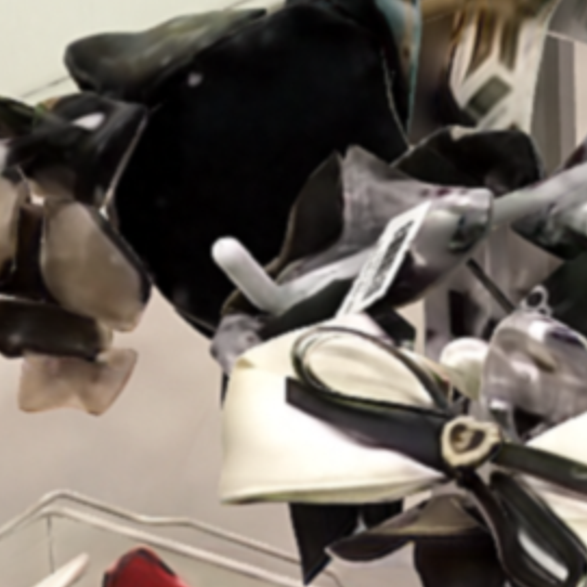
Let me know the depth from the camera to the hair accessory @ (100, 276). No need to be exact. Approximately 82 cm.
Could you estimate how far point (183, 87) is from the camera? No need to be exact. Approximately 84 cm.
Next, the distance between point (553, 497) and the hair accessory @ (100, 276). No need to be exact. Approximately 20 cm.
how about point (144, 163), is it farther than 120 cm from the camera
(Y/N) N.
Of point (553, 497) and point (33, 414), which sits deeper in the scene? Point (33, 414).
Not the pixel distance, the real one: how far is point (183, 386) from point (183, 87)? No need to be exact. Approximately 142 cm.
